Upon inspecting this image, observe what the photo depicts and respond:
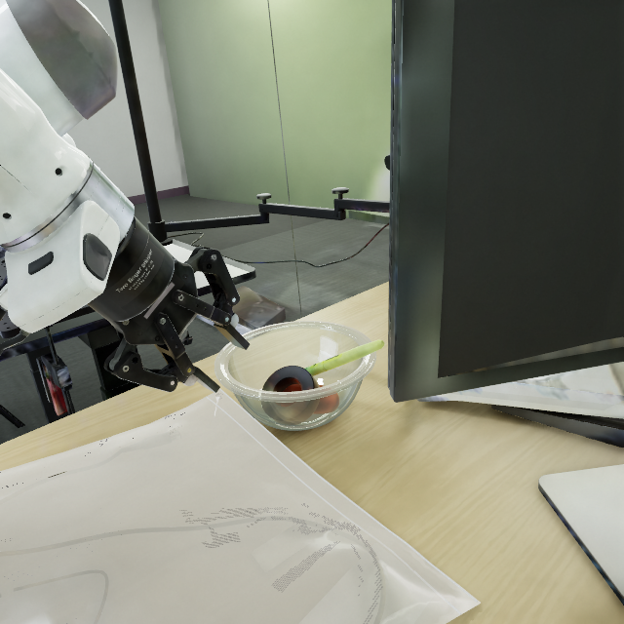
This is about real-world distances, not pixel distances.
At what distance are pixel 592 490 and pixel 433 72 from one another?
0.391 m

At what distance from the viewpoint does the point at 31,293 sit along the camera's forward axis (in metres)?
0.327

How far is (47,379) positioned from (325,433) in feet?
1.860

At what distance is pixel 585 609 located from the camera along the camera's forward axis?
358 mm

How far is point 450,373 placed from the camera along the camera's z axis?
30.2cm

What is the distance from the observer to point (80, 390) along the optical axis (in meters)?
2.107

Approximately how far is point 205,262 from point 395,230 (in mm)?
238

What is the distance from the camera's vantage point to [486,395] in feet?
1.805

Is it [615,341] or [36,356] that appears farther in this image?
[36,356]

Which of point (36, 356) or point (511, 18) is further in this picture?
point (36, 356)

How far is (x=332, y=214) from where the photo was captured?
1.145 m

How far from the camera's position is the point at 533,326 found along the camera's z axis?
28.3 centimetres

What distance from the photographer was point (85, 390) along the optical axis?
2.104 meters

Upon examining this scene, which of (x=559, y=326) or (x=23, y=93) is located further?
(x=23, y=93)

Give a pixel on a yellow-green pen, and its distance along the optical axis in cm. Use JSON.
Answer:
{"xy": [352, 353], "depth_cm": 55.9}

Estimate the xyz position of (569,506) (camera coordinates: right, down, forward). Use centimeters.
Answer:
(21.7, 16.4, 43.5)

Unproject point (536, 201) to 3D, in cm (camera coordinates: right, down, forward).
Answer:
(11.0, -5.4, 25.2)

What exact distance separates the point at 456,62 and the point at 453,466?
0.383m
